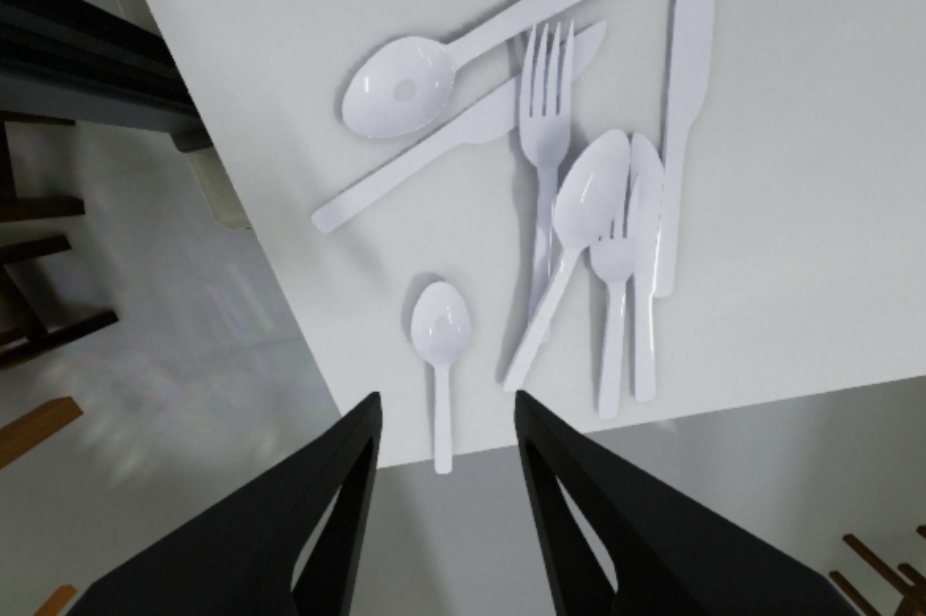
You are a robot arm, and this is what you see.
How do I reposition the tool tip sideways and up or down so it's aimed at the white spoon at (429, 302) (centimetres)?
left 1.0 centimetres and up 1.1 centimetres

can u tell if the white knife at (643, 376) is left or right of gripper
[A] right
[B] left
A

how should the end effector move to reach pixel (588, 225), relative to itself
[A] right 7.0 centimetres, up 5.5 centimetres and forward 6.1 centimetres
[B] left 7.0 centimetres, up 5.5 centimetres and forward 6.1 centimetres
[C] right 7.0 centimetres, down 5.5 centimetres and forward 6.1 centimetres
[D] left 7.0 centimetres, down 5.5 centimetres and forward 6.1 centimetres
A

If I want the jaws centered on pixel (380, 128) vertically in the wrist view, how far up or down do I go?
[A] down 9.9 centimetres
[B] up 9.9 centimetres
B

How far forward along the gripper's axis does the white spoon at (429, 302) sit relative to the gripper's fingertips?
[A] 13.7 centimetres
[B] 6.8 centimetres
B

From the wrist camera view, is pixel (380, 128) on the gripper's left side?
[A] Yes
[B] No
A

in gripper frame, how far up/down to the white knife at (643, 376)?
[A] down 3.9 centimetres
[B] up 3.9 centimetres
A

